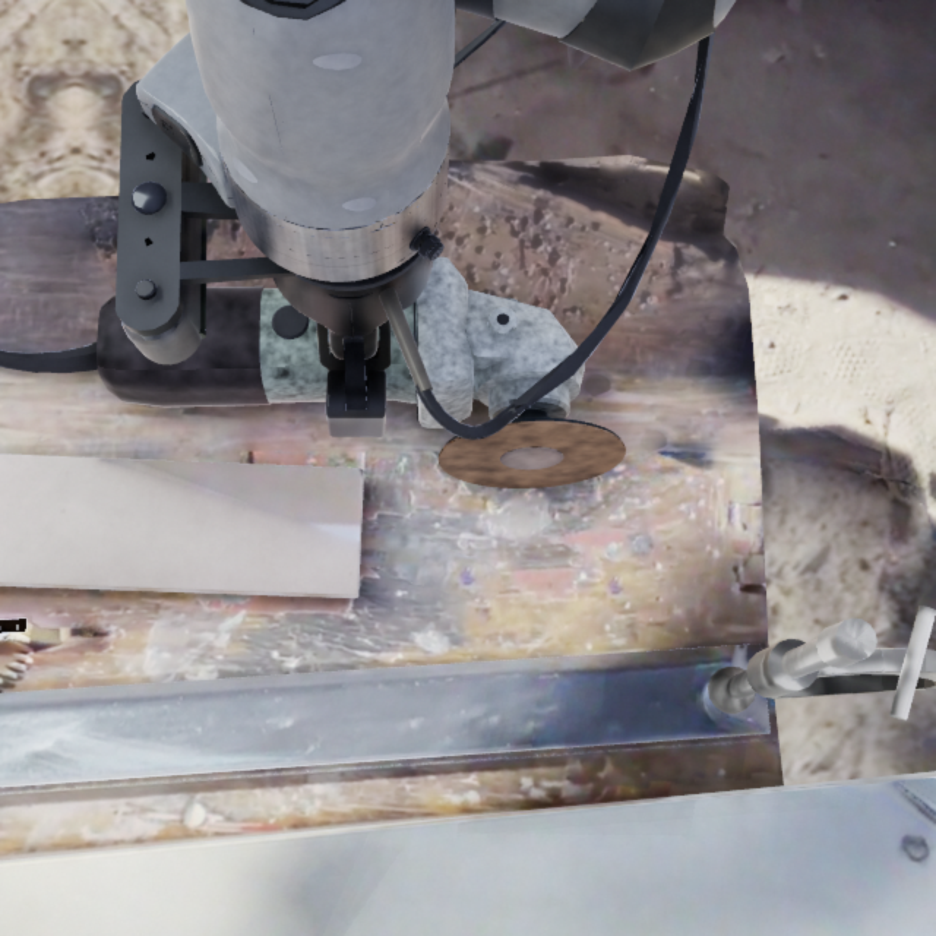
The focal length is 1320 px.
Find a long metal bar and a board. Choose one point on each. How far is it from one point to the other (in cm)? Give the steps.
Long metal bar: pixel (426, 723), depth ~ 70.7 cm
Board: pixel (46, 512), depth ~ 70.5 cm
Gap across the image ~ 23.3 cm
Depth gap = 70.7 - 70.5 = 0.2 cm
Distance = sqrt(gap across the image**2 + depth gap**2) = sqrt(23.3**2 + 0.2**2) = 23.3 cm
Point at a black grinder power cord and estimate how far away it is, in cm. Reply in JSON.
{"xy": [79, 360], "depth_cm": 70.2}
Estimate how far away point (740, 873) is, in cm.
66.0
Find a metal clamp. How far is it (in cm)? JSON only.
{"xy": [851, 639], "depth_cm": 52.7}
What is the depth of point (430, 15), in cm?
40.2
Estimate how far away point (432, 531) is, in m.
0.733
